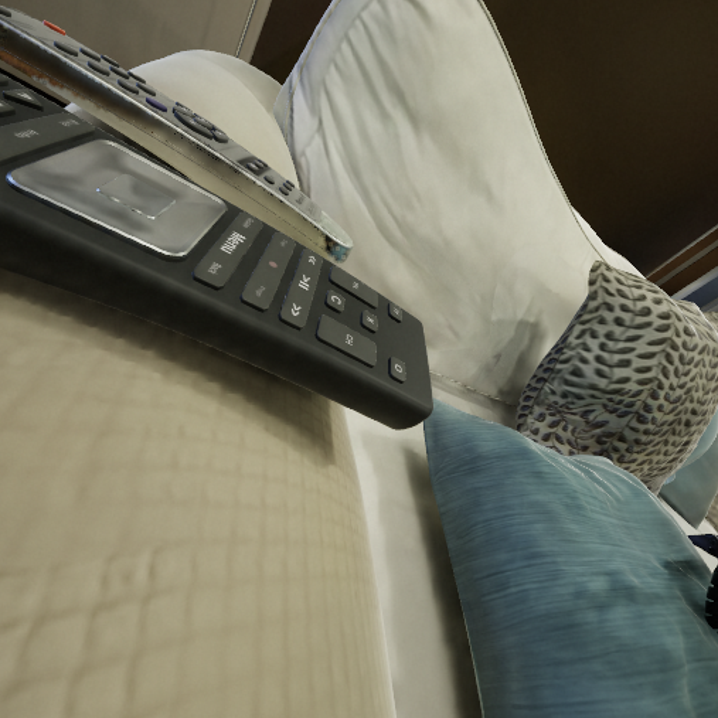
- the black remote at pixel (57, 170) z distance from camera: 3 inches.
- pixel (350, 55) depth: 13 inches.
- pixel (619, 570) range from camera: 10 inches.
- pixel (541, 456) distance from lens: 12 inches.
